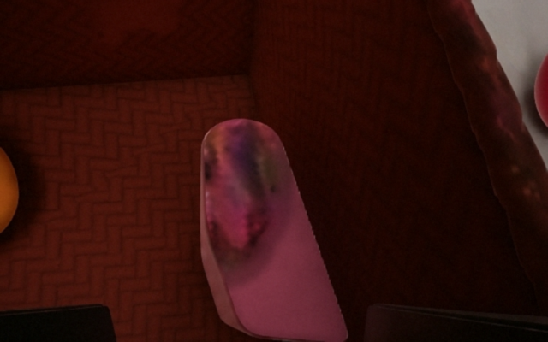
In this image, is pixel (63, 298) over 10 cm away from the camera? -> Yes.
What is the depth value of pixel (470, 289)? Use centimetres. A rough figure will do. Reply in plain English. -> I'd say 9 cm.
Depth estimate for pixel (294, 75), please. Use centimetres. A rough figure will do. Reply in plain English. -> Approximately 18 cm.
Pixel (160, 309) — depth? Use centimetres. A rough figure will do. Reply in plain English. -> Looks like 21 cm.
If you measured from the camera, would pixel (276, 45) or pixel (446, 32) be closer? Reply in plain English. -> Pixel (446, 32), it seems.
